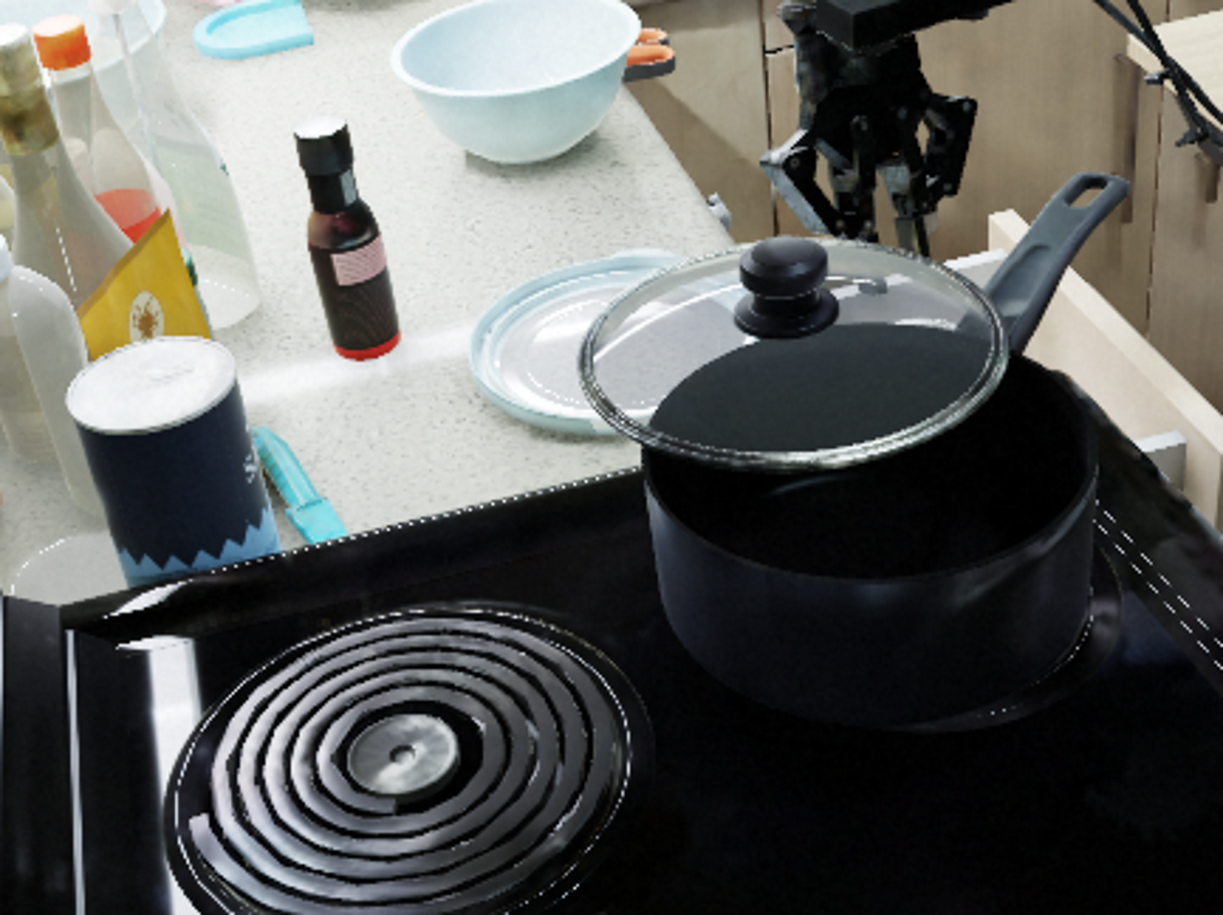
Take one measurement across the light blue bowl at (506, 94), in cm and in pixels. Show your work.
Real size ≈ 16.2 cm
Edge pixels: (398, 77), (621, 77)
Size in pixels = 621 - 398 = 223 px
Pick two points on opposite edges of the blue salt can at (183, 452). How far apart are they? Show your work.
Real size ≈ 8.3 cm
Edge pixels: (90, 476), (250, 436)
Size in pixels = √((250 - 90)² + (476 - 436)²) = 165 px
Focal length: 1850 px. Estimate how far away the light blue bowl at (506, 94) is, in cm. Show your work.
Distance from the camera = focal length · real size / size in pixels = 1850 · 16.2 / 223 = 134.4 cm
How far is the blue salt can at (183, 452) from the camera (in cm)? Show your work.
Distance from the camera = focal length · real size / size in pixels = 1850 · 8.3 / 165 = 93.1 cm
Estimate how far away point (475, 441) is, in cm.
109.2
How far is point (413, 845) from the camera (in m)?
0.76
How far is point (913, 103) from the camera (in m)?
1.07
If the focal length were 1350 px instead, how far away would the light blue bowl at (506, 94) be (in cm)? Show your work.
Distance from the camera = focal length · real size / size in pixels = 1350 · 16.2 / 223 = 98.1 cm
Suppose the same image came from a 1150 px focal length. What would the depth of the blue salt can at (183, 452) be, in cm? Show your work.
Distance from the camera = focal length · real size / size in pixels = 1150 · 8.3 / 165 = 57.8 cm
